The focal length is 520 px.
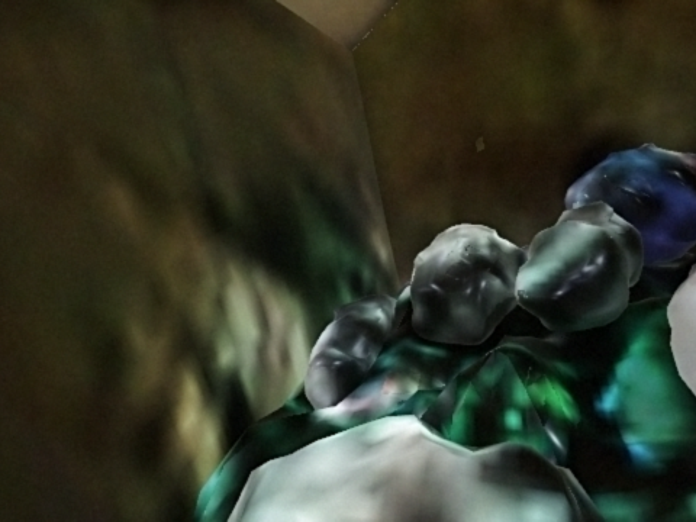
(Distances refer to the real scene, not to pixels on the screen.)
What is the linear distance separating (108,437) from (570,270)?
0.426 ft

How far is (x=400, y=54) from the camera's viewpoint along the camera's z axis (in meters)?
0.28

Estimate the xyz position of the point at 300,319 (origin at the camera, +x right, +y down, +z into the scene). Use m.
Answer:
(-0.019, 0.025, 0.218)

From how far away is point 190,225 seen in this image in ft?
0.55

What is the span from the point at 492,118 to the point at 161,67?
17.0cm

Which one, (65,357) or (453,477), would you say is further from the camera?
(65,357)

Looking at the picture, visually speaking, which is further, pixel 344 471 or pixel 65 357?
pixel 65 357

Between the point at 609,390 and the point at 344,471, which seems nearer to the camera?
the point at 344,471

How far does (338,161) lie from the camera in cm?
26.1

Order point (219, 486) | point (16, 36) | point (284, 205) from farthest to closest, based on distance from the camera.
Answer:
point (284, 205) → point (219, 486) → point (16, 36)

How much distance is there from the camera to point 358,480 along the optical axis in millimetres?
78

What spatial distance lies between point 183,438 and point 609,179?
0.624ft

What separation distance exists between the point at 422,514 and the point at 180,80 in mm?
154

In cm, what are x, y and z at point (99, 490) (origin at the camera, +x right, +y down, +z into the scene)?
(-5.7, 5.3, 12.2)

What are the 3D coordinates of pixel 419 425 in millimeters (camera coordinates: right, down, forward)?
(12, 28, 88)

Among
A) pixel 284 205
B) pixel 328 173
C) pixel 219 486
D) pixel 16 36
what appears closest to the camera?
pixel 16 36

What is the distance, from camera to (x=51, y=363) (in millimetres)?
120

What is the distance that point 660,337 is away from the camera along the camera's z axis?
0.14m

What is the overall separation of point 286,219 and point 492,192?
126mm

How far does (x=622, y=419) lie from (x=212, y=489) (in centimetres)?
11.5

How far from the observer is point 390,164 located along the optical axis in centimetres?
29.7

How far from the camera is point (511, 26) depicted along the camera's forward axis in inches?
10.09

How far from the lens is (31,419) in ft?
0.35
